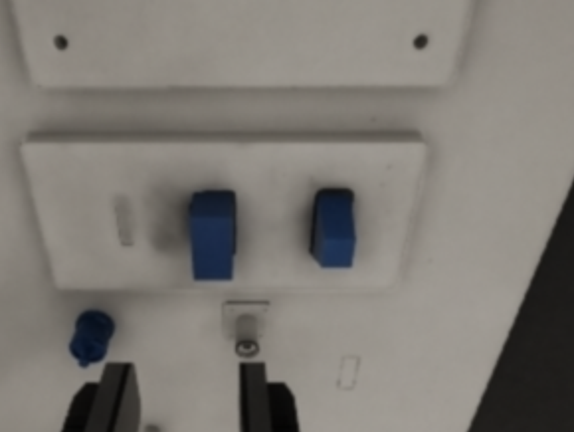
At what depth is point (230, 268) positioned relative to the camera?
15.5 cm

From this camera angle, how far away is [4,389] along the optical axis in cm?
20.2

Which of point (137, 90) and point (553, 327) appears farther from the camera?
point (553, 327)

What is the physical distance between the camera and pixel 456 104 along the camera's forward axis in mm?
165

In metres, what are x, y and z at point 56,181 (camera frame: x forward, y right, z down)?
(0.155, -0.068, -0.010)

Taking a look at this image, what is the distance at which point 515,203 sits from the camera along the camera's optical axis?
0.182 meters

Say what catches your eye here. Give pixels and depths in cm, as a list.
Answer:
- blue stepped cylinder (101, 327): 18.3 cm
- blue block (341, 236): 15.3 cm

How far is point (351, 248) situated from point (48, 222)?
93 millimetres

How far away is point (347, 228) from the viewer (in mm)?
156

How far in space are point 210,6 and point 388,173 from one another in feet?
0.217

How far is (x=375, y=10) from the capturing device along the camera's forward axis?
0.143 metres

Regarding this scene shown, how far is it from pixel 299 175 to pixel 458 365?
0.365ft

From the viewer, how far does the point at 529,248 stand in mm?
191

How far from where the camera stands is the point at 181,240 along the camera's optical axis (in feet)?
0.549

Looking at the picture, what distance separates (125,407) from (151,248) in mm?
59

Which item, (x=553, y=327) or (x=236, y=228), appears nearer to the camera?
(x=236, y=228)

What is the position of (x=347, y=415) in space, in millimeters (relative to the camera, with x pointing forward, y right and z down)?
(224, 26, 88)

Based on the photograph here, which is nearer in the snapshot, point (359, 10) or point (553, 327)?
point (359, 10)
